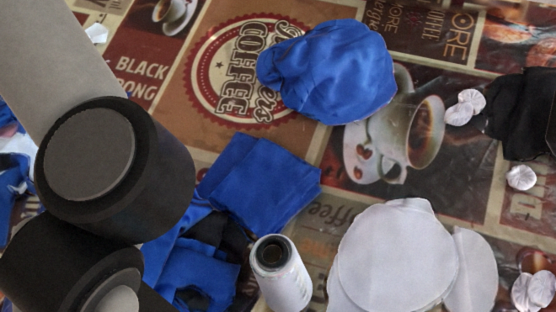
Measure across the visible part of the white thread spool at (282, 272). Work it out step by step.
True size ~ 4.1 cm
Edge pixels: (258, 284), (303, 263)
Apparent size = sqrt((303 - 258)**2 + (284 - 263)**2) = 50 px
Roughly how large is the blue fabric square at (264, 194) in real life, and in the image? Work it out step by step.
True size ~ 9.0 cm
Edge pixels: (241, 220), (298, 156)
Apparent size = sqrt((298 - 241)**2 + (220 - 156)**2) = 86 px
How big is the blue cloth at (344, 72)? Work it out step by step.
True size ~ 13.4 cm
Edge pixels: (280, 87), (393, 62)
Apparent size = sqrt((393 - 280)**2 + (87 - 62)**2) = 116 px
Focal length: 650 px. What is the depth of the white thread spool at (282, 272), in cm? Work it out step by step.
Distance = focal length * true size / apparent size = 650 * 4.1 / 50 = 53.3 cm
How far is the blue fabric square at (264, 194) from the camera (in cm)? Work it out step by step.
Distance = focal length * true size / apparent size = 650 * 9.0 / 86 = 68.0 cm
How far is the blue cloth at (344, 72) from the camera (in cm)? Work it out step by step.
Distance = focal length * true size / apparent size = 650 * 13.4 / 116 = 75.1 cm
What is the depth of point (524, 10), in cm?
78.8
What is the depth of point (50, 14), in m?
0.364
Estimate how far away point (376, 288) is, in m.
0.605
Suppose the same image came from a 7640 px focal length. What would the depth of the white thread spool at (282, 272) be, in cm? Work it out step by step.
Distance = focal length * true size / apparent size = 7640 * 4.1 / 50 = 626.5 cm
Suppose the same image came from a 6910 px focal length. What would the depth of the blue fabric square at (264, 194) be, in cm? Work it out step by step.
Distance = focal length * true size / apparent size = 6910 * 9.0 / 86 = 723.1 cm
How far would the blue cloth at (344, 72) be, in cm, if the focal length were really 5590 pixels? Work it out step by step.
Distance = focal length * true size / apparent size = 5590 * 13.4 / 116 = 645.7 cm
